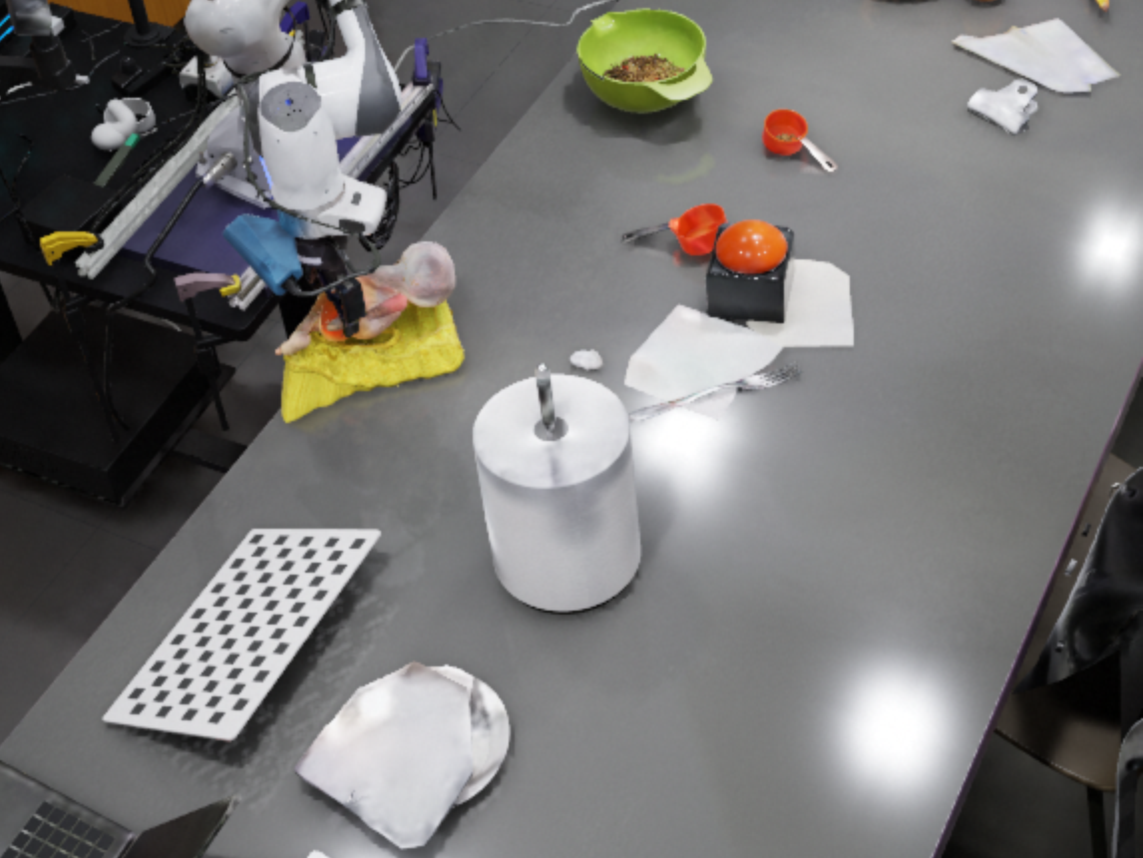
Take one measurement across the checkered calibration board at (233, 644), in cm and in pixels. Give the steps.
True size ≈ 30.5 cm
Edges: (165, 732), (325, 529)
Size in pixels = √((325 − 165)² + (732 − 529)²) = 258 px
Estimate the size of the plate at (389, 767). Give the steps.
True size ≈ 17.4 cm
Edges: (351, 698), (474, 794)
Size in pixels = √((474 − 351)² + (794 − 698)²) = 156 px
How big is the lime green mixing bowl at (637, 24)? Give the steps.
True size ≈ 19.2 cm
Edges: (582, 70), (705, 49)
Size in pixels = √((705 − 582)² + (70 − 49)²) = 125 px
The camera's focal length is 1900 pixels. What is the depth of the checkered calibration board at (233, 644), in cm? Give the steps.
Distance = focal length × true size ÷ size in pixels = 1900 × 30.5 ÷ 258 = 224.6 cm
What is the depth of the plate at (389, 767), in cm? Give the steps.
Distance = focal length × true size ÷ size in pixels = 1900 × 17.4 ÷ 156 = 211.9 cm
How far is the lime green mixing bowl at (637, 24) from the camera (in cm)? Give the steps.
Distance = focal length × true size ÷ size in pixels = 1900 × 19.2 ÷ 125 = 291.8 cm
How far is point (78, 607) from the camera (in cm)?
341.6
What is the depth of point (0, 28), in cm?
318.1
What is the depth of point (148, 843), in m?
1.918
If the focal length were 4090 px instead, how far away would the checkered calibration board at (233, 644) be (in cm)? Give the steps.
Distance = focal length × true size ÷ size in pixels = 4090 × 30.5 ÷ 258 = 483.5 cm
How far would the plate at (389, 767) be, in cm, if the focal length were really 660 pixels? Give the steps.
Distance = focal length × true size ÷ size in pixels = 660 × 17.4 ÷ 156 = 73.6 cm
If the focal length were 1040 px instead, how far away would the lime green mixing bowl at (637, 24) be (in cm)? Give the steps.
Distance = focal length × true size ÷ size in pixels = 1040 × 19.2 ÷ 125 = 159.7 cm
